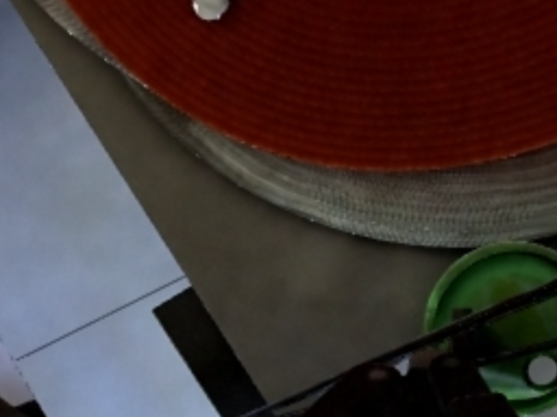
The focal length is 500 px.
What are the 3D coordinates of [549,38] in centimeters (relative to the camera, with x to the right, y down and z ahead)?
(11.6, -7.3, 20.6)

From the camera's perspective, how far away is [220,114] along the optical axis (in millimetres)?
258

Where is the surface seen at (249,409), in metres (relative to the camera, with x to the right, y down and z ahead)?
(-0.014, 0.108, 0.267)

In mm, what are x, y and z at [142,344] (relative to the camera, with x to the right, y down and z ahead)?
(-145, 163, 626)

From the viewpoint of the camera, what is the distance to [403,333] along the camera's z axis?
241mm

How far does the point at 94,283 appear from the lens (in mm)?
646

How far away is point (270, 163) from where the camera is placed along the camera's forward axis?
259mm

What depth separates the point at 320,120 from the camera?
241 mm

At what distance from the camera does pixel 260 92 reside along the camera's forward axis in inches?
9.90

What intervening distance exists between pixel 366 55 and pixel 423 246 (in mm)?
90

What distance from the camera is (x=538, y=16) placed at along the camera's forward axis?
0.685 ft

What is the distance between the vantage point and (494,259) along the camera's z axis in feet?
0.58

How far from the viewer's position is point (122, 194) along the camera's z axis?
2.101 ft

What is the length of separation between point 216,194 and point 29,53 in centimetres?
48.1
